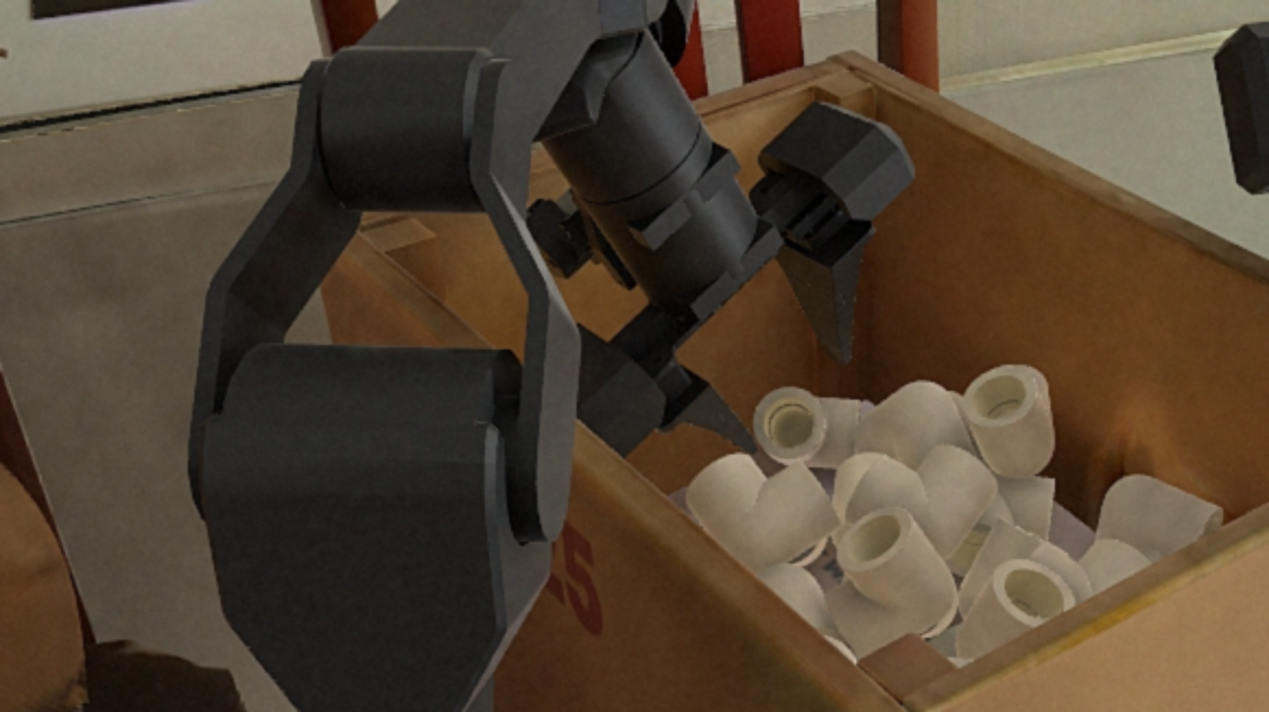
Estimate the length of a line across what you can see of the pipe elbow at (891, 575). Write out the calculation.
Actual size ≈ 4.7 cm
Opposite edges: (832, 615), (932, 548)
Size in pixels = √((932 − 832)² + (615 − 548)²) = 120 px
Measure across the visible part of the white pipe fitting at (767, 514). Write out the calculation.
Actual size ≈ 5.0 cm
Opposite edges: (727, 455), (795, 556)
Size in pixels = √((795 − 727)² + (556 − 455)²) = 122 px
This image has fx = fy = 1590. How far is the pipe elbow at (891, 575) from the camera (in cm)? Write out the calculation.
Distance from the camera = focal length × actual size ÷ size in pixels = 1590 × 4.7 ÷ 120 = 62.3 cm
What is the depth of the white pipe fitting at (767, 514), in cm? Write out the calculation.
Distance from the camera = focal length × actual size ÷ size in pixels = 1590 × 5.0 ÷ 122 = 65.2 cm
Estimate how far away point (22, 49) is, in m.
0.91
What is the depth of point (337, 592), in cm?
36.5
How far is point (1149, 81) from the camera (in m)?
1.06
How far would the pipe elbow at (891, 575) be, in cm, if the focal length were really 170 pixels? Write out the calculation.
Distance from the camera = focal length × actual size ÷ size in pixels = 170 × 4.7 ÷ 120 = 6.7 cm
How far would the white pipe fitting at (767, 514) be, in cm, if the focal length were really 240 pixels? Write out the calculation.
Distance from the camera = focal length × actual size ÷ size in pixels = 240 × 5.0 ÷ 122 = 9.8 cm
